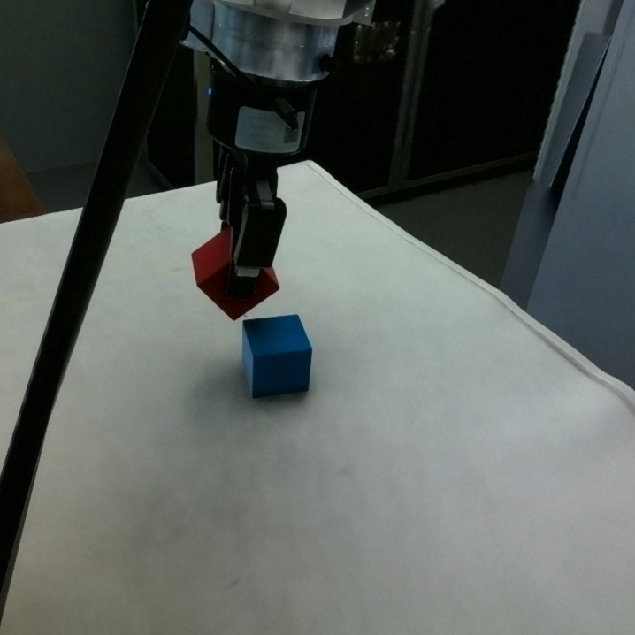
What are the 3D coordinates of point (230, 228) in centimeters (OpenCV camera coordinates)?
(-7.2, -7.4, 56.7)

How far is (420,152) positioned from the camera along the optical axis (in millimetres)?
2415

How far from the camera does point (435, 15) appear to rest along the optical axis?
83.40 inches

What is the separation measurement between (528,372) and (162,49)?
1.988ft

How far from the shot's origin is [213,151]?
1.957m

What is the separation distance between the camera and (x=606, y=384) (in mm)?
627

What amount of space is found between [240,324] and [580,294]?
92.9 cm

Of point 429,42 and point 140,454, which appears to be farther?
point 429,42

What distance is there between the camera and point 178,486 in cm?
51.0

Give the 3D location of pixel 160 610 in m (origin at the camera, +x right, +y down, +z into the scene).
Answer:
(-0.099, 0.184, 0.434)

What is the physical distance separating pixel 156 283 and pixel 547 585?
46.0 centimetres

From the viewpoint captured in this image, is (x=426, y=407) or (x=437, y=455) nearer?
(x=437, y=455)

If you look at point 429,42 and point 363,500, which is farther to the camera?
point 429,42

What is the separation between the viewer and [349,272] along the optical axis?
756 millimetres

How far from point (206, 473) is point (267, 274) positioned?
16.2 centimetres

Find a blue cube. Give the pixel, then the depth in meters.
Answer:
(266,355), 0.561 meters

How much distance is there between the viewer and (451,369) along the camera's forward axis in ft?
2.100

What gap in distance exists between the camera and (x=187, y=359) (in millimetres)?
623
